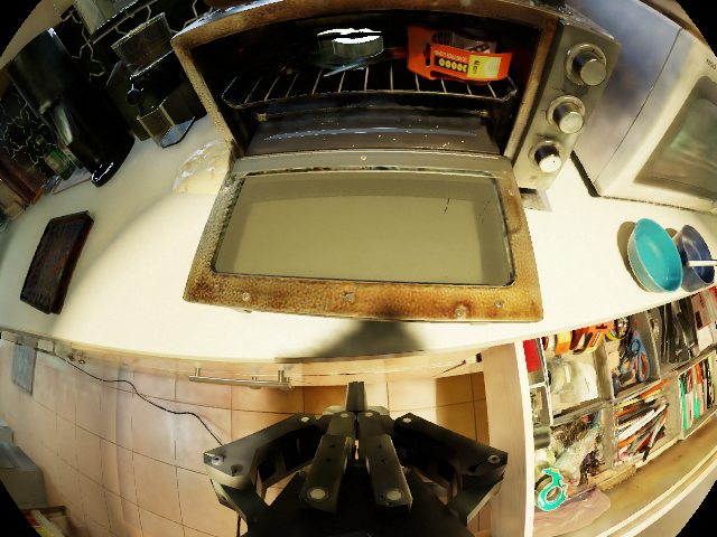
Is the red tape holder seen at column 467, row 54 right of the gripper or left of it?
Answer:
Right.
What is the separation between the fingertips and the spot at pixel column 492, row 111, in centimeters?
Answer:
Roughly 36 centimeters.
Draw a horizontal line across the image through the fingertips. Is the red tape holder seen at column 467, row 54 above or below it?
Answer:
Above.
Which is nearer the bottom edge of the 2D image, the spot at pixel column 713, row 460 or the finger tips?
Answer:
The spot at pixel column 713, row 460.
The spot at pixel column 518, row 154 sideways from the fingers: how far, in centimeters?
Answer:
Right by 18 centimeters.
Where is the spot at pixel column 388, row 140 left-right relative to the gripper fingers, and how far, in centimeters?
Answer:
Right by 4 centimeters.
